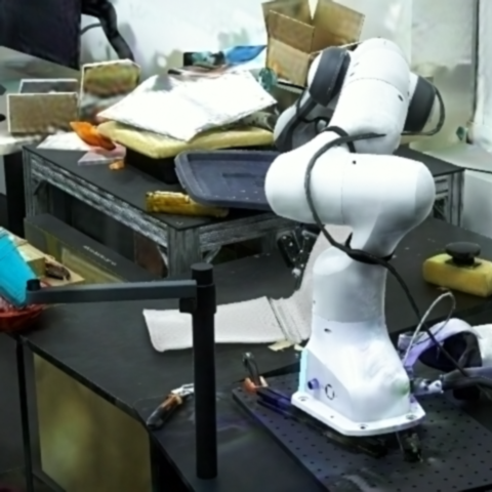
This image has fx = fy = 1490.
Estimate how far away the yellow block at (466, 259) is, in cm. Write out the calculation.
Actual size: about 9.7 cm
Edges: (458, 290), (471, 243)
Size in the image = sqrt((471 - 458)^2 + (290 - 243)^2) = 49 px
Depth = focal length * actual size / size in the image = 1490 * 9.7 / 49 = 295.0 cm
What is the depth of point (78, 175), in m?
3.394
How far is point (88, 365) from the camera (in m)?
2.592
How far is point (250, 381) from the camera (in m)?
2.435
